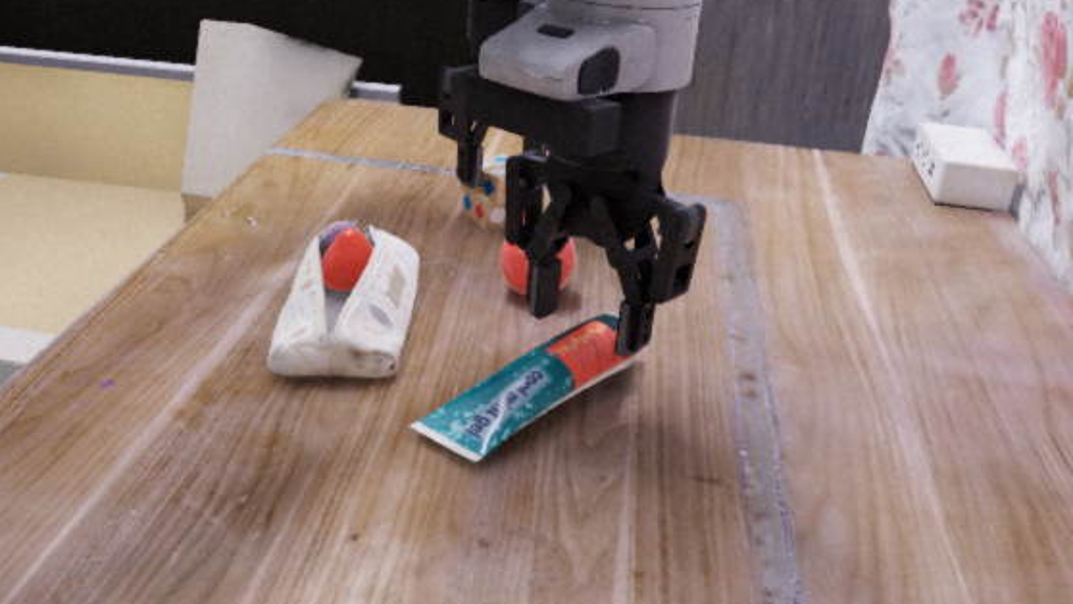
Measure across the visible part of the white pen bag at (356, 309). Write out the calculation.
True span ≈ 8.5 cm
Endpoints: (291, 292), (409, 323)
Apparent span = √((409 - 291)² + (323 - 292)²) = 122 px
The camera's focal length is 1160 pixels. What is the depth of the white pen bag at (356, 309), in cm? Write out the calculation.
Depth = focal length · true span / apparent span = 1160 · 8.5 / 122 = 80.8 cm
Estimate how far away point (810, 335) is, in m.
0.853
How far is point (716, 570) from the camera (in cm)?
59.4
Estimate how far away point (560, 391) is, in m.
0.711
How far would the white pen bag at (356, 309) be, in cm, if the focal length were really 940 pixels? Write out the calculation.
Depth = focal length · true span / apparent span = 940 · 8.5 / 122 = 65.5 cm
